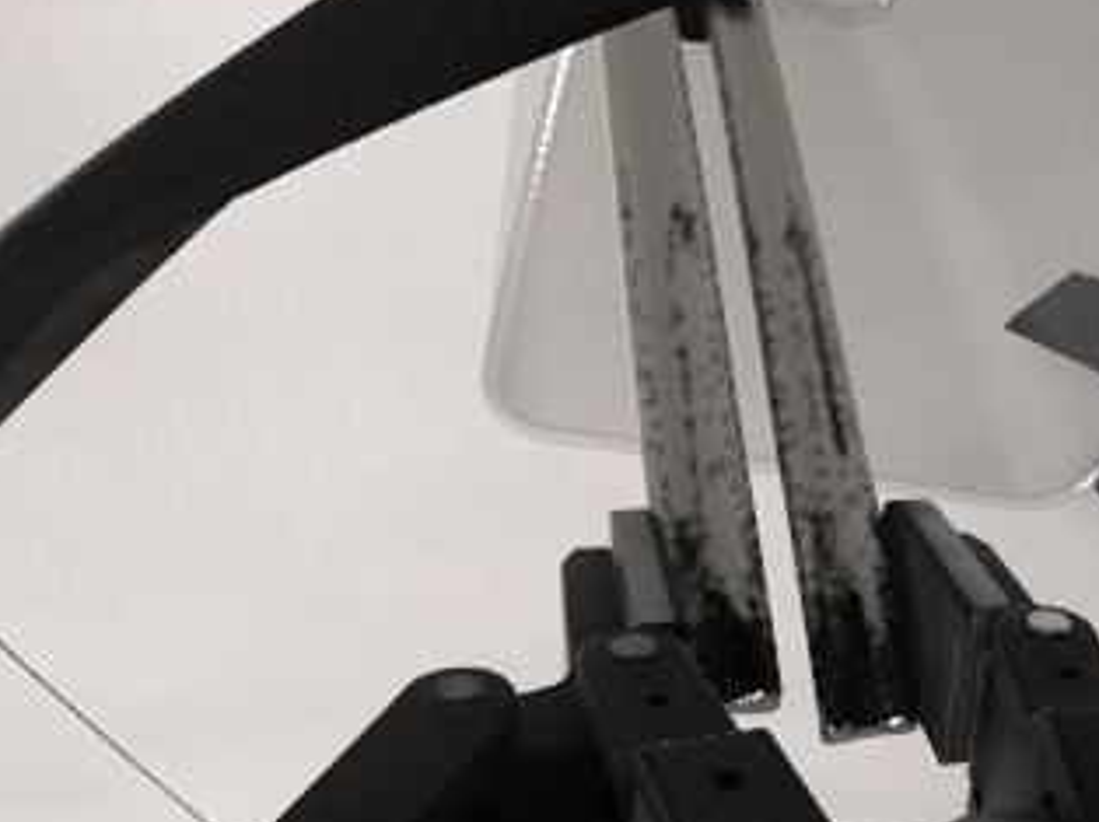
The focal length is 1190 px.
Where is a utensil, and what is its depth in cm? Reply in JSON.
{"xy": [873, 666], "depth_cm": 14.9}
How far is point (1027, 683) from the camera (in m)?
0.11
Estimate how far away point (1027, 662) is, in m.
0.12
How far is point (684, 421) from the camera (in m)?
0.17
